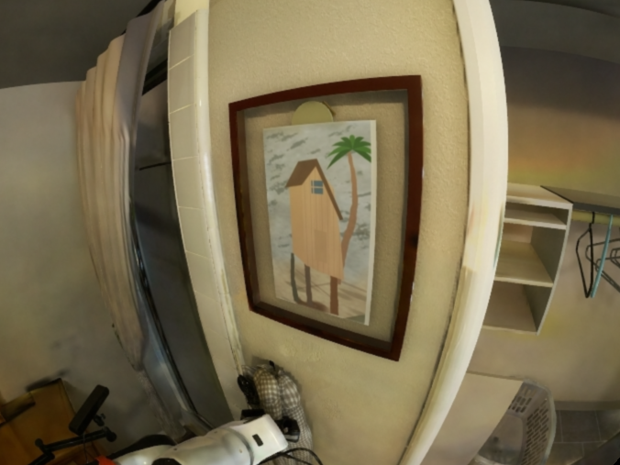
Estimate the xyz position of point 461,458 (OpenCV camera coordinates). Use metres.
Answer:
(0.557, 0.827, 0.631)

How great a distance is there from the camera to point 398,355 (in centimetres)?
35.7

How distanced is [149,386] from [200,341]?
69.2cm

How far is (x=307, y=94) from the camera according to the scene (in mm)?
316

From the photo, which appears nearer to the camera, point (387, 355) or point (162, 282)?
point (387, 355)

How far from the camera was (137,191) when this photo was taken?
92.8 centimetres

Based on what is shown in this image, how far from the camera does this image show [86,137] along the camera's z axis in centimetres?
65.3

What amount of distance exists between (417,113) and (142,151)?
3.098ft

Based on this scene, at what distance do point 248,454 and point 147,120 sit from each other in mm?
981

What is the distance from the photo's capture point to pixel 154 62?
617mm

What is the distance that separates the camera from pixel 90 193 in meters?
0.720

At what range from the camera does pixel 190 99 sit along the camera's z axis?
455 mm

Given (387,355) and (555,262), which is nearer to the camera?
(387,355)

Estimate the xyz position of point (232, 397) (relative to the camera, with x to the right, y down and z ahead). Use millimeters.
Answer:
(-242, 526, 723)

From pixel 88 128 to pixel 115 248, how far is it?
42.1 cm

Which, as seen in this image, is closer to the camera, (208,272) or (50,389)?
(208,272)

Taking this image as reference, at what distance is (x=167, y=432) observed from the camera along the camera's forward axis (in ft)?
4.042
